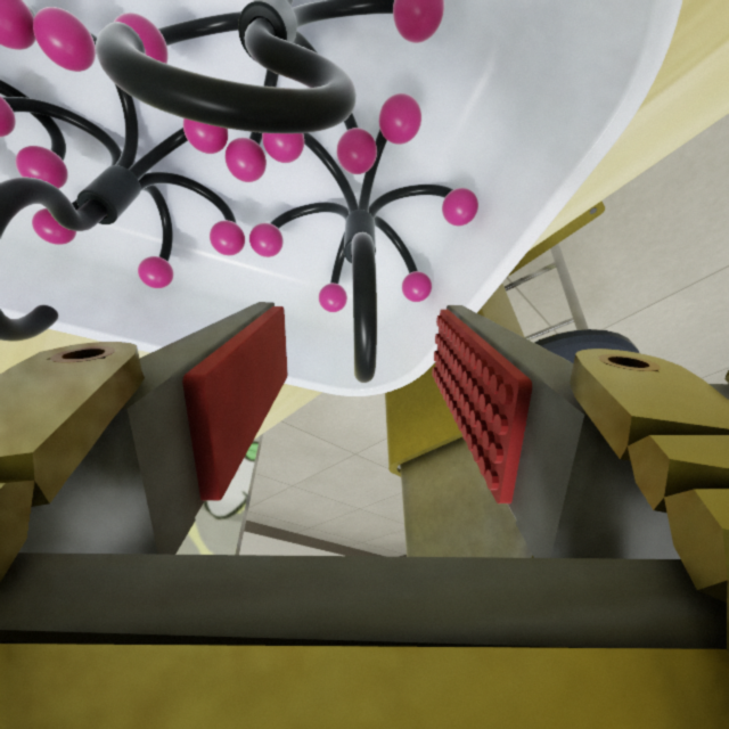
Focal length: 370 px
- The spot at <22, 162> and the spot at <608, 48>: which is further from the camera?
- The spot at <22, 162>
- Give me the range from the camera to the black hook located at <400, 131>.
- 16 centimeters
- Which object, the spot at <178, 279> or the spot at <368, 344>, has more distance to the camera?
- The spot at <178, 279>
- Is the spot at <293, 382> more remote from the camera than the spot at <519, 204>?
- Yes
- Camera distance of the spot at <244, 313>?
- 9 centimeters
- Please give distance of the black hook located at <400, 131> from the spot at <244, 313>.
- 13 centimeters
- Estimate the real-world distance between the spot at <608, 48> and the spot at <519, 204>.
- 6 centimeters
